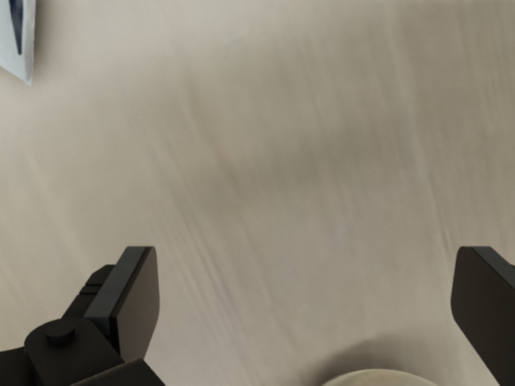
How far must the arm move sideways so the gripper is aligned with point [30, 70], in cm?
left by 10.3cm
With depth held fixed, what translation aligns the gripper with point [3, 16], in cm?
left by 10.9cm, up by 7.0cm
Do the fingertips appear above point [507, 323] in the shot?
yes
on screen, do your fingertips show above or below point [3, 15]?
below
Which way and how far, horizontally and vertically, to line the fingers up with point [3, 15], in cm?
left by 11.0cm, up by 7.1cm
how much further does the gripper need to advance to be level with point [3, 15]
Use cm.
about 7.2cm
